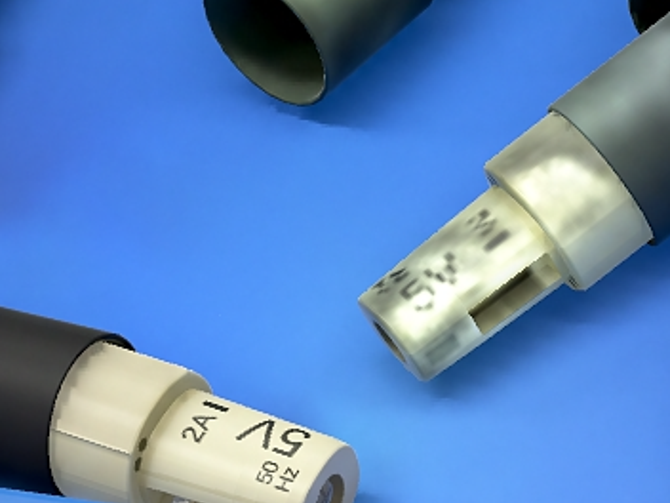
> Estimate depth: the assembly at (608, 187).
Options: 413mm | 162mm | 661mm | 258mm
661mm
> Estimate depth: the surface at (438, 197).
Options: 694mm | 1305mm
694mm
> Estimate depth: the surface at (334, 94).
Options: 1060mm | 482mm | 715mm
715mm
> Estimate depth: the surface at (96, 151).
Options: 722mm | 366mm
722mm
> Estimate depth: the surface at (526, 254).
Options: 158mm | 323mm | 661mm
661mm
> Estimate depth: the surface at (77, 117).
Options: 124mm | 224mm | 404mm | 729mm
729mm
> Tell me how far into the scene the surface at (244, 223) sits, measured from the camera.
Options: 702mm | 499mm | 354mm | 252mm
702mm
